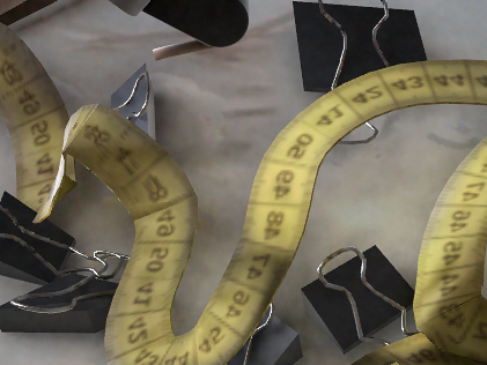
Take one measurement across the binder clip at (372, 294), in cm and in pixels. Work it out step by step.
Physical span ≈ 2.4 cm
Opposite edges: (326, 334), (399, 273)
Apparent span = √((399 − 326)² + (334 − 273)²) = 95 px
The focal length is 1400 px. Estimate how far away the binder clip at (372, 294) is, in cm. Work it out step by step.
Depth = focal length × physical span ÷ apparent span = 1400 × 2.4 ÷ 95 = 35.4 cm
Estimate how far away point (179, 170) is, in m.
0.350
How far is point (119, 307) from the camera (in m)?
0.337
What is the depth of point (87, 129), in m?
0.349
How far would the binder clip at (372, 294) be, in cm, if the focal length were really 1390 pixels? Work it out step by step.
Depth = focal length × physical span ÷ apparent span = 1390 × 2.4 ÷ 95 = 35.1 cm
